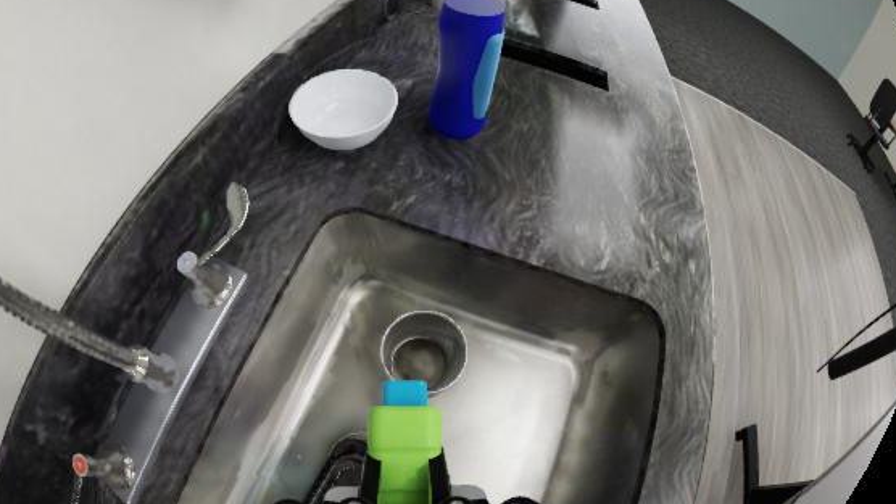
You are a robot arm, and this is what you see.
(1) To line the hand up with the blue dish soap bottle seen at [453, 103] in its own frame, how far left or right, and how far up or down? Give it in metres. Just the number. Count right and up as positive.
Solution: 0.06, 0.25
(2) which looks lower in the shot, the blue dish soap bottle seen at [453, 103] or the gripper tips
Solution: the gripper tips
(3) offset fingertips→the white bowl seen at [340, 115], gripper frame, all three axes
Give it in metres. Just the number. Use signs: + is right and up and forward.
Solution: -0.08, 0.26, 0.32
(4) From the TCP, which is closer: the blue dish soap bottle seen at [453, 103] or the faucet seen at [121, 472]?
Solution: faucet
